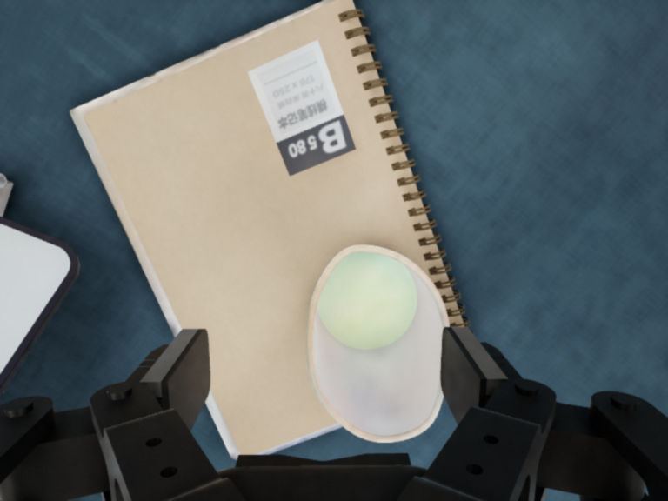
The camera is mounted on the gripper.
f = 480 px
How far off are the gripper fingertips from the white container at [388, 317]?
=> 0.108 metres
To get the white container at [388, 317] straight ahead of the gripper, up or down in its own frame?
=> down
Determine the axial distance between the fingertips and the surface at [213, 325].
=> 0.107 metres
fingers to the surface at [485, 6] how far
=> 0.194 metres
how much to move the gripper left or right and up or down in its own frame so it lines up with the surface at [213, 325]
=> 0.062 metres left; 0.032 metres down
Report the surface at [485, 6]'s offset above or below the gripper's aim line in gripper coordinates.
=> 0.132 metres up
